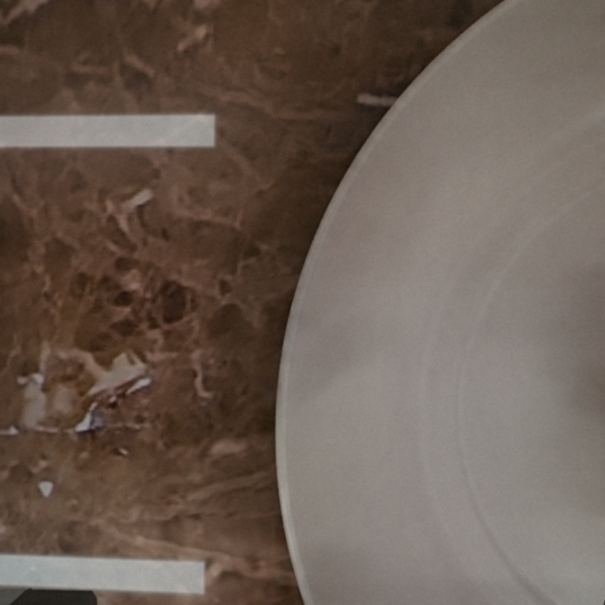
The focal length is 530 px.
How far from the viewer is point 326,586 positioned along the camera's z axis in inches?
5.18

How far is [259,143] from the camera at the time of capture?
0.166 metres

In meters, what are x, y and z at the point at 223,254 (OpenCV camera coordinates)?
(-0.025, -0.015, 0.167)

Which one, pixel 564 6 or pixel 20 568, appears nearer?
pixel 564 6

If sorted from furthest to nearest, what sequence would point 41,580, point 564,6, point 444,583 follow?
point 41,580, point 444,583, point 564,6

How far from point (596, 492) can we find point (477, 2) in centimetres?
15.0

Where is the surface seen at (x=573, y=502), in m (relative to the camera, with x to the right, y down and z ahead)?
(0.079, 0.058, 0.154)

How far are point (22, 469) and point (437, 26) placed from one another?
0.193 meters

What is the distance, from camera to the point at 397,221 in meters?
0.142

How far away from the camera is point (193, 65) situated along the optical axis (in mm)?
168

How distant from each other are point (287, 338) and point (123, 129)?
94mm

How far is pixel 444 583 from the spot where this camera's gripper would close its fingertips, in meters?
0.084

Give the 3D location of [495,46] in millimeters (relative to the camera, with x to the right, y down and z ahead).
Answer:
(47, -62, 129)

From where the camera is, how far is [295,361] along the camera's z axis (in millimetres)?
129

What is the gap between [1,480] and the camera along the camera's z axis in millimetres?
174

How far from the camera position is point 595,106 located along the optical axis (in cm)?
14.8

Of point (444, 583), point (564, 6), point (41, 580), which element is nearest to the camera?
point (564, 6)

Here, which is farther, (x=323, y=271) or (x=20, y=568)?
(x=20, y=568)

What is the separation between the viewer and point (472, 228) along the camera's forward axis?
0.502 feet

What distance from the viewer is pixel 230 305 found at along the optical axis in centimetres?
16.7

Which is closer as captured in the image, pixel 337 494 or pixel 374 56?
pixel 337 494

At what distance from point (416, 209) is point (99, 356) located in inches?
4.30

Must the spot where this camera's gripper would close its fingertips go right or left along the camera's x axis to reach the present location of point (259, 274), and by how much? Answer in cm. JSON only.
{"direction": "left", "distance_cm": 2.0}

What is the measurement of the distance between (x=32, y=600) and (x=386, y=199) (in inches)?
4.35

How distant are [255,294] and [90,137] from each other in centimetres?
7.4

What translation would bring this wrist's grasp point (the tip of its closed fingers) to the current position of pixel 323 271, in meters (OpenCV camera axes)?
(-0.001, -0.059, 0.048)

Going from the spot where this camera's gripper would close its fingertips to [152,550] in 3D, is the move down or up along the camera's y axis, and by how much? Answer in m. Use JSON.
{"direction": "down", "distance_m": 0.029}
